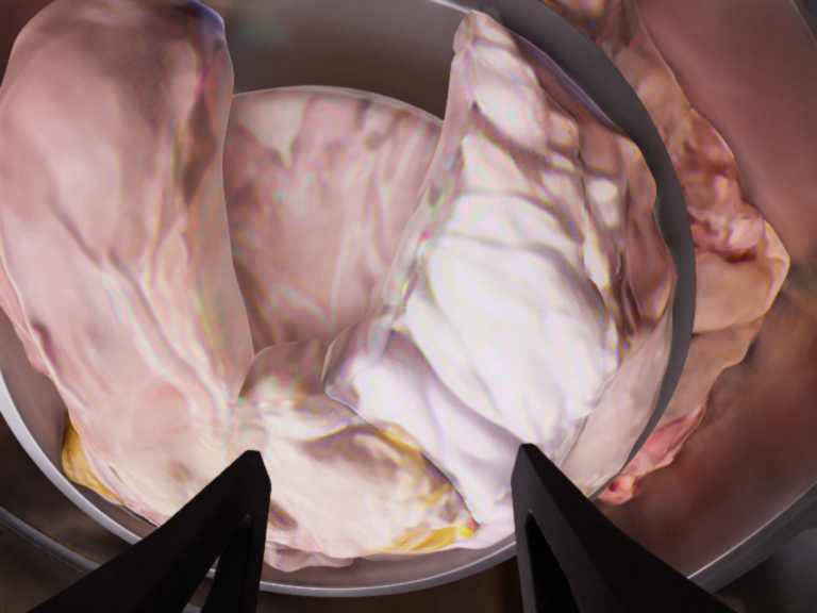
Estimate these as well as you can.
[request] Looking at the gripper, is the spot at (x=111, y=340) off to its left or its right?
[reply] Left.
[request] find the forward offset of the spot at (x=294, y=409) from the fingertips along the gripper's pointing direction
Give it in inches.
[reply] 1.5 in.
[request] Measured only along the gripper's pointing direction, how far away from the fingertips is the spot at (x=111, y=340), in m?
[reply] 0.027 m.
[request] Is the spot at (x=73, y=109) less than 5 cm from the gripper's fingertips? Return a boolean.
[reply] False
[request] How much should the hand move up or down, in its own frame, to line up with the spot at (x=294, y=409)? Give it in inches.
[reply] 0.7 in down.
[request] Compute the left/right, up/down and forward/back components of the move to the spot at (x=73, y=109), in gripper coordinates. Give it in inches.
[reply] 3.4 in to the left, 3.3 in up, 1.4 in forward.
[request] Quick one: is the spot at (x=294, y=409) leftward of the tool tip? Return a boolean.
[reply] True
